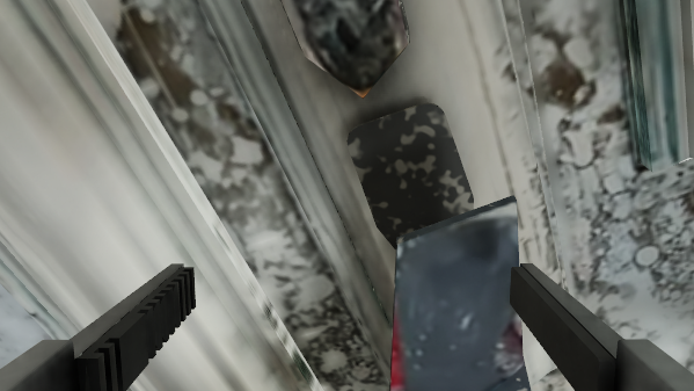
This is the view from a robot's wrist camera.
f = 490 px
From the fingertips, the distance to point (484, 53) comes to 12.2 cm.
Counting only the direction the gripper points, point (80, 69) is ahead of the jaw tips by 7.9 cm.
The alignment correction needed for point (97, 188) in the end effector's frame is 11.9 cm to the left and 1.4 cm up.
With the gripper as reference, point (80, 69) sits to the left.
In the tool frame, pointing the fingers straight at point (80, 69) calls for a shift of 11.8 cm to the left and 6.7 cm up.
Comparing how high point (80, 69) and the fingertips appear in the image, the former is higher.
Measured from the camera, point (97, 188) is 22.7 cm away.
